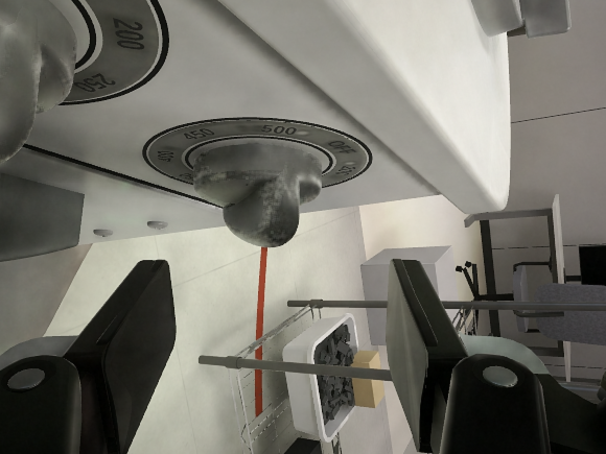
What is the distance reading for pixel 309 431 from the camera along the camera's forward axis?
56.18 inches

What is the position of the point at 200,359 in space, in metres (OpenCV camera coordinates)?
(-0.271, 0.349, 1.293)

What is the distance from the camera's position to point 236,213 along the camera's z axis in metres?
0.128

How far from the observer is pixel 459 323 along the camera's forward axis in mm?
1284

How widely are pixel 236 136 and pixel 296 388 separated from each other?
4.593 ft

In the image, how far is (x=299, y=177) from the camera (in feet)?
0.389

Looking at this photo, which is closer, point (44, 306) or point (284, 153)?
point (284, 153)

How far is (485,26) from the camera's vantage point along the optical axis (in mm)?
164

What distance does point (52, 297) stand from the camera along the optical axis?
29.2 centimetres

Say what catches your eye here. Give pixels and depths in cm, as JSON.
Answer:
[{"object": "oven knob", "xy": [264, 204], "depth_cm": 11.6}]

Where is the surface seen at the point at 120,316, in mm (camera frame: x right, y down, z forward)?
(-32, 16, 86)

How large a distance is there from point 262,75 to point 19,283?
0.831ft

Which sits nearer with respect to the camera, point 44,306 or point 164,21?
point 164,21

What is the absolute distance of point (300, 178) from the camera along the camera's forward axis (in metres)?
0.119

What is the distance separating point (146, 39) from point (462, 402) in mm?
67

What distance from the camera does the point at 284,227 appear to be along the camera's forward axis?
0.115 metres

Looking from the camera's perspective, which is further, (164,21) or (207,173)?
(207,173)

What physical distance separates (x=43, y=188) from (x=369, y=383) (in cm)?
151.5
